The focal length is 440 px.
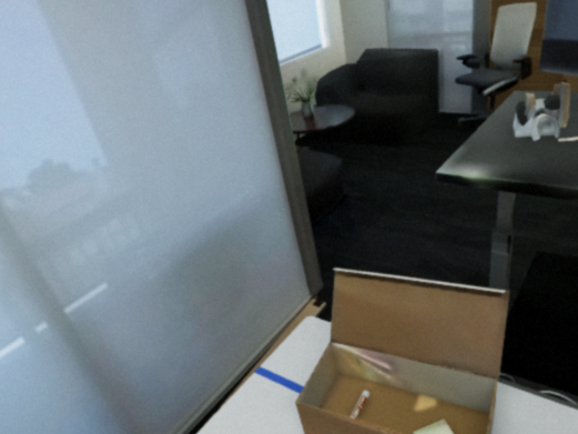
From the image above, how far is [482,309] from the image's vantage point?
907 mm

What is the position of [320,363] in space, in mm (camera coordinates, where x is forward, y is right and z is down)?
(1052, 77, 357)

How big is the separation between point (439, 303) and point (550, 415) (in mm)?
360

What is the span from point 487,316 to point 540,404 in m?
0.277

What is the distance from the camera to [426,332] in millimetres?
972

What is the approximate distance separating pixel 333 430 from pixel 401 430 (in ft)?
0.524

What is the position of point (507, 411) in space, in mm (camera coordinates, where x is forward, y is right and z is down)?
(957, 506, 452)

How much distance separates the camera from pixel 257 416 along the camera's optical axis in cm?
109.4

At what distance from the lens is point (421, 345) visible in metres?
0.980

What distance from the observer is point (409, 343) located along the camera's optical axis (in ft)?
3.259

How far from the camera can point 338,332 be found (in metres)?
1.086

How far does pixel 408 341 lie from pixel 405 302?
92 millimetres

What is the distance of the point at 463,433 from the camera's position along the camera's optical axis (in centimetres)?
92.9

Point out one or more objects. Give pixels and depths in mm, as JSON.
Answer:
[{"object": "cardboard box", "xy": [395, 346], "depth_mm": 1012}]

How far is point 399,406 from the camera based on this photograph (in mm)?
1021
